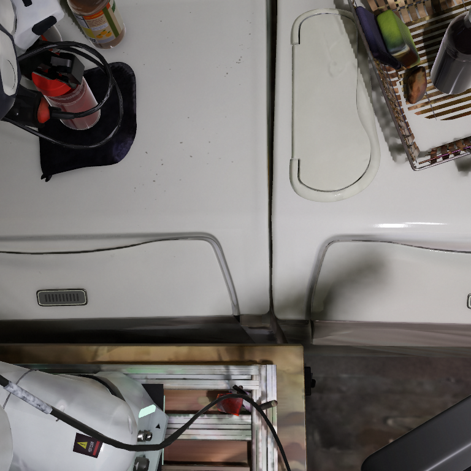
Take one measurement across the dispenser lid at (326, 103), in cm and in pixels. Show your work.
Physical span ≈ 10.1 cm
Edges: (292, 103), (356, 103)
Apparent span = 356 - 292 = 64 px
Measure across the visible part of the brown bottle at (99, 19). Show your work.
Physical span ≈ 6.6 cm
Edges: (81, 27), (118, 11)
Apparent span = √((118 - 81)² + (27 - 11)²) = 40 px
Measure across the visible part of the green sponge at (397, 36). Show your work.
Physical span ≈ 10.2 cm
Edges: (387, 9), (409, 68)
Apparent span = √((409 - 387)² + (68 - 9)²) = 63 px
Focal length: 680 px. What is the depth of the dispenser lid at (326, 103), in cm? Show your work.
Depth = focal length · physical span / apparent span = 680 · 10.1 / 64 = 107.3 cm
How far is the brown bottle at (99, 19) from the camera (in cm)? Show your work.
Depth = focal length · physical span / apparent span = 680 · 6.6 / 40 = 112.2 cm
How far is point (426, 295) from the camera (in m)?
1.042
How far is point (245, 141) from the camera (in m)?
1.084
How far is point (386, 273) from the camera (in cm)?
104.1
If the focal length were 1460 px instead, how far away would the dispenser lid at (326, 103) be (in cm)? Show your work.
Depth = focal length · physical span / apparent span = 1460 · 10.1 / 64 = 230.4 cm
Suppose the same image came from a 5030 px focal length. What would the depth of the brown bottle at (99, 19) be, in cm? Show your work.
Depth = focal length · physical span / apparent span = 5030 · 6.6 / 40 = 830.0 cm
